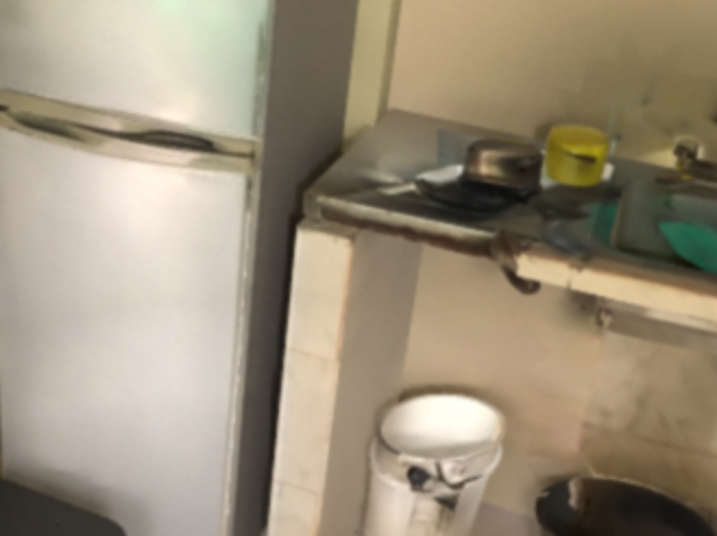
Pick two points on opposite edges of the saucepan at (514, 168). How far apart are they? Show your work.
Physical size ≈ 14.5 cm
Opposite edges: (464, 165), (542, 170)
Size in the image = √((542 − 464)² + (170 − 165)²) = 78 px
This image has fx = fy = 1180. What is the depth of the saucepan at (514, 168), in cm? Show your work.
Distance from the camera = focal length × physical size ÷ size in the image = 1180 × 14.5 ÷ 78 = 219.4 cm
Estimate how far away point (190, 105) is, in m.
2.126
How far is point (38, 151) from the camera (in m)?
2.278
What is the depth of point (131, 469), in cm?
253.5
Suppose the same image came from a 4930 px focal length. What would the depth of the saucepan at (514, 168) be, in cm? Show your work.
Distance from the camera = focal length × physical size ÷ size in the image = 4930 × 14.5 ÷ 78 = 916.5 cm
